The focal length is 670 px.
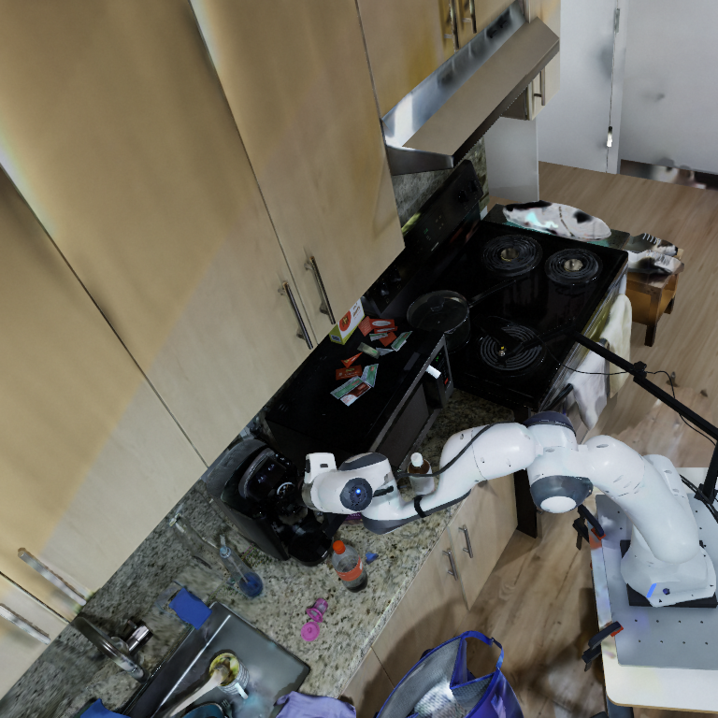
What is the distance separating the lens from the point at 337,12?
4.345 ft

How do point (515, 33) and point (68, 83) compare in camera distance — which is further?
point (515, 33)

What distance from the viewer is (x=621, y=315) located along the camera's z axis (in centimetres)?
224.9

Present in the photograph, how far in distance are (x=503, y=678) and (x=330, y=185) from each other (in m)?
1.144

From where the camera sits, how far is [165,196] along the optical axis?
1136 millimetres

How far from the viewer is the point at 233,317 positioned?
4.473 feet

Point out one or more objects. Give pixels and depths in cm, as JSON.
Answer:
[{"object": "black appliance", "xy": [222, 476], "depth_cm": 177.4}, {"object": "cabinet door", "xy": [258, 51], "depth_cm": 119.8}]

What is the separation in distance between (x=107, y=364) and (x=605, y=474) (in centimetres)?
96.5

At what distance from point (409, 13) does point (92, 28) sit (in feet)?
2.653

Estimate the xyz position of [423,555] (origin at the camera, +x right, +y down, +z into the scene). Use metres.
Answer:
(0.179, 0.542, 1.835)

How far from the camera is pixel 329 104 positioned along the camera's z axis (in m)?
1.391

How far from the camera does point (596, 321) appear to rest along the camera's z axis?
2.280 m

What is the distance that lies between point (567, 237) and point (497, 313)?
0.483m

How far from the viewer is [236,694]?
181.4 centimetres

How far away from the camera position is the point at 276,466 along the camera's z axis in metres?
1.689

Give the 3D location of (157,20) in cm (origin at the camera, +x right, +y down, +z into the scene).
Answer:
(-30.9, -52.0, 102.2)

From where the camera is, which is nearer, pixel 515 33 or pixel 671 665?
pixel 671 665

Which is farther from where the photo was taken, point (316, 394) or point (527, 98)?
point (527, 98)
